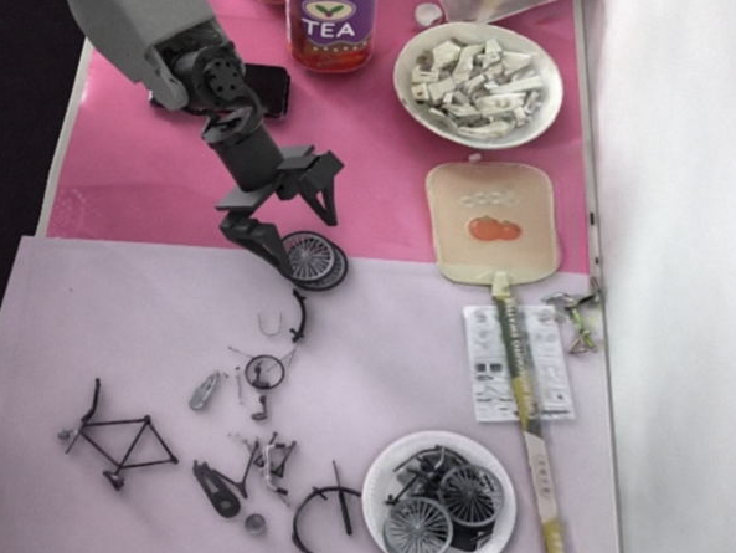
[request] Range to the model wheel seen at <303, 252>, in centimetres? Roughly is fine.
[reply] about 124 cm
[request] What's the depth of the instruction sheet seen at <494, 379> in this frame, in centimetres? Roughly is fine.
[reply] about 118 cm
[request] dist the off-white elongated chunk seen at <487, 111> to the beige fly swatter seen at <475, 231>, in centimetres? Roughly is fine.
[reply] about 16 cm
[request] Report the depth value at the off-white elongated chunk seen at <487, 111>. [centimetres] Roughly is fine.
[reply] about 135 cm
